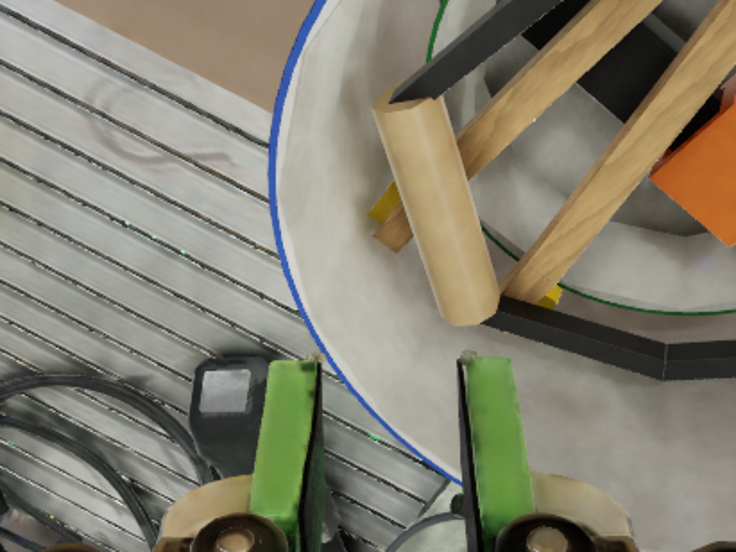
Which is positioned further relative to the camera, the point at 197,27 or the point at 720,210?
the point at 197,27

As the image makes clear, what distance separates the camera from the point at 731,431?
9.65 inches

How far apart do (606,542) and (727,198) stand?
0.099m

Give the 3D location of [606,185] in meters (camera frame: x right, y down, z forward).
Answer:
(0.048, -0.018, 0.209)

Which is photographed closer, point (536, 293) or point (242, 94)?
point (536, 293)

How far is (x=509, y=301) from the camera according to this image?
22.9cm

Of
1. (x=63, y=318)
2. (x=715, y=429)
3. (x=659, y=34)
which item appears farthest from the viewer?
(x=63, y=318)

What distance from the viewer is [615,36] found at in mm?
192

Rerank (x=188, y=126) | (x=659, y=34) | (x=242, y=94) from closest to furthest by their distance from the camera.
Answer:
1. (x=659, y=34)
2. (x=242, y=94)
3. (x=188, y=126)

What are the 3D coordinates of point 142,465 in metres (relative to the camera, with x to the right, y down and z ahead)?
(-0.150, 0.126, 0.675)

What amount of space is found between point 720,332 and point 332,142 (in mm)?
123

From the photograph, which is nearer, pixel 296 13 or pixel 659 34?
pixel 659 34

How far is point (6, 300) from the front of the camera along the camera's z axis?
2.022ft

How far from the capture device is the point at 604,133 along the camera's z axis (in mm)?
237

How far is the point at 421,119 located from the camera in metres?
0.199

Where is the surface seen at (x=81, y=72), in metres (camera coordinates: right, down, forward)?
(-0.141, -0.100, 0.500)

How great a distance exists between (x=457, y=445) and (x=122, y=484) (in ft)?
1.631

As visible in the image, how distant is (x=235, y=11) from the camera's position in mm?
319

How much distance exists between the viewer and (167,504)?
694 millimetres

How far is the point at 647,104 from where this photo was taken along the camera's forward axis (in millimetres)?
198

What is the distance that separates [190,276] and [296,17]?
27.0 centimetres

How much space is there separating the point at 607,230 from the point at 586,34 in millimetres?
67

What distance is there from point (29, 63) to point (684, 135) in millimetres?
384
